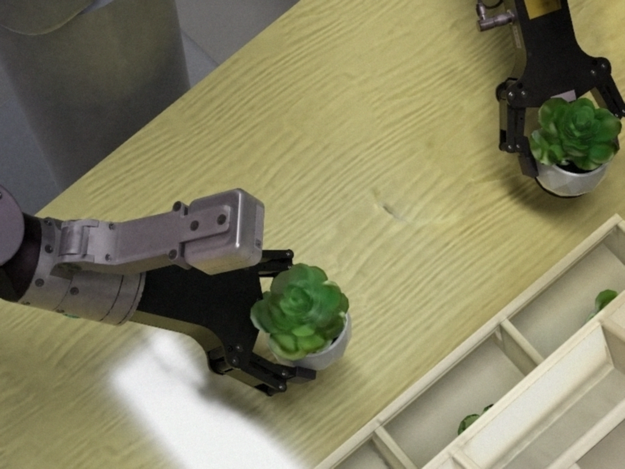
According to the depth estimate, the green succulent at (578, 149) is 0.893 meters from the camera.
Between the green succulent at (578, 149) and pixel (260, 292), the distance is 0.273 meters.
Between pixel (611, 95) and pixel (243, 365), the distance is 0.377 meters.
